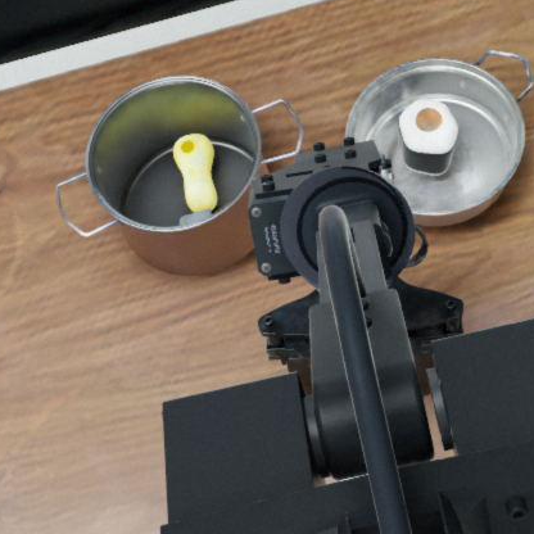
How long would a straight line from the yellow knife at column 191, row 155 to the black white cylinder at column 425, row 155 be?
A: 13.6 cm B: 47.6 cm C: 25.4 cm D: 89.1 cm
A
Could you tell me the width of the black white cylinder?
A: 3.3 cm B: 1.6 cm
A
